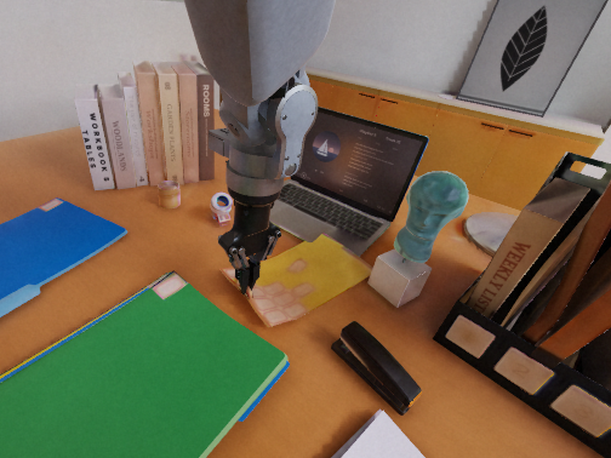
Query: closer to camera: the blue folder located at 39,240 or the brown slab located at 589,236?
Result: the brown slab
Query: closer to camera: the point at 246,333 or the green folder located at 126,405?
Result: the green folder located at 126,405
Query: closer to camera: the point at 350,264 or the point at 609,419?
Result: the point at 609,419
Query: closer to camera: the point at 415,255 or the point at 148,310?
Result: the point at 148,310
Query: Find the distance between the point at 221,69 and the camera.
Result: about 24.8 cm
Query: what is distance of the point at 251,84 to the camera
Result: about 23.9 cm
